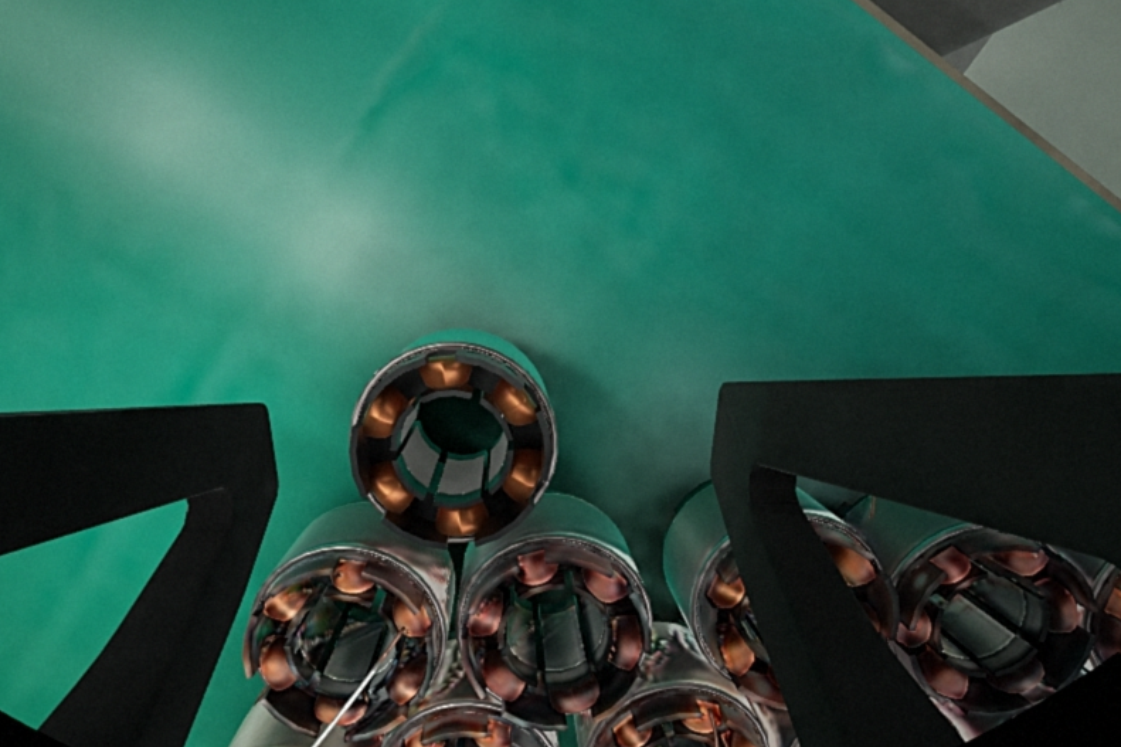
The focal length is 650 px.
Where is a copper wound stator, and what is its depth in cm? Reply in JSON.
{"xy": [506, 384], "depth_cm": 13.3}
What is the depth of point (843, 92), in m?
0.16
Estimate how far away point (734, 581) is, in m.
0.14
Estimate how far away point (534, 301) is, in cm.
16.7
